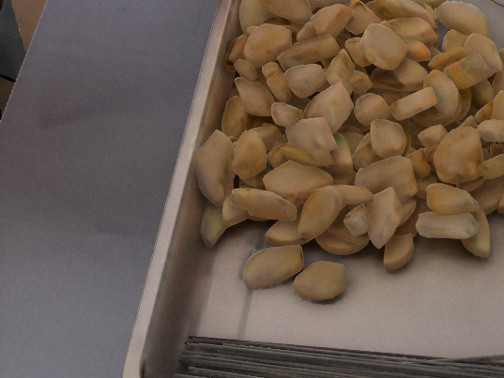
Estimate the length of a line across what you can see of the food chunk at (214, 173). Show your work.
Real span ≈ 4.9 cm
Endpoints: (213, 132), (216, 205)
Span in the image = √((216 − 213)² + (205 − 132)²) = 73 px
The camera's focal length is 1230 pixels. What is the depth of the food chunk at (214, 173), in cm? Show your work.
Depth = focal length × real span / span in the image = 1230 × 4.9 / 73 = 82.6 cm
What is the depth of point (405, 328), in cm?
79.4
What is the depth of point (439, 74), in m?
0.845
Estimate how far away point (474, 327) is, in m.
0.793
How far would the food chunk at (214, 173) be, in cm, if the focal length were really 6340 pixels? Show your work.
Depth = focal length × real span / span in the image = 6340 × 4.9 / 73 = 425.6 cm
